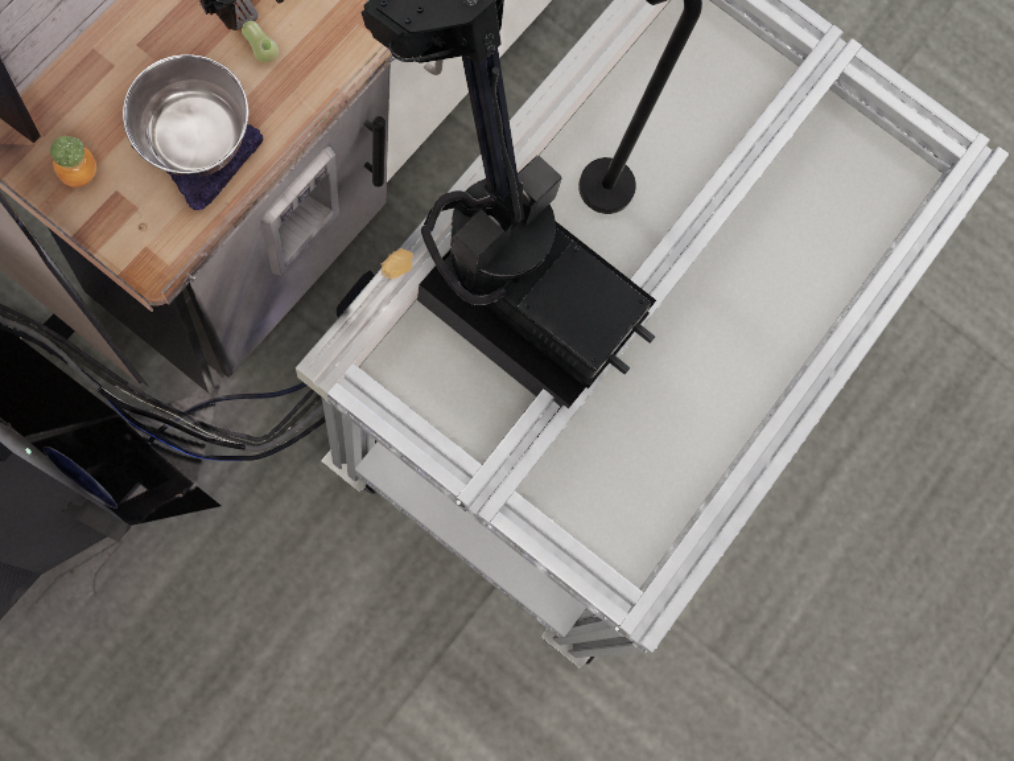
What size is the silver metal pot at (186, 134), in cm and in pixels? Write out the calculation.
Actual size: about 11.4 cm
Edge pixels: (126, 94), (243, 133)
Size in pixels = sqrt((243 - 126)^2 + (133 - 94)^2) = 123 px
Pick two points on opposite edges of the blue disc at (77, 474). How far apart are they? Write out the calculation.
Actual size: about 10.4 cm
Edge pixels: (43, 446), (116, 507)
Size in pixels = sqrt((116 - 43)^2 + (507 - 446)^2) = 95 px
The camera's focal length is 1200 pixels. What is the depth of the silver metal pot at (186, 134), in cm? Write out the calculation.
Depth = focal length * actual size / size in pixels = 1200 * 11.4 / 123 = 111.2 cm
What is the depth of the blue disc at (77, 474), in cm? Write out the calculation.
Depth = focal length * actual size / size in pixels = 1200 * 10.4 / 95 = 131.4 cm
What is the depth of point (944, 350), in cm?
178.4
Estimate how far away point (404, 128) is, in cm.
162.1
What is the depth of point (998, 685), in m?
1.673
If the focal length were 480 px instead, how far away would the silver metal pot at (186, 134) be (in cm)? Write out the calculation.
Depth = focal length * actual size / size in pixels = 480 * 11.4 / 123 = 44.5 cm
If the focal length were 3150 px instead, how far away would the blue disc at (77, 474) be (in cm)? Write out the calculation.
Depth = focal length * actual size / size in pixels = 3150 * 10.4 / 95 = 344.8 cm
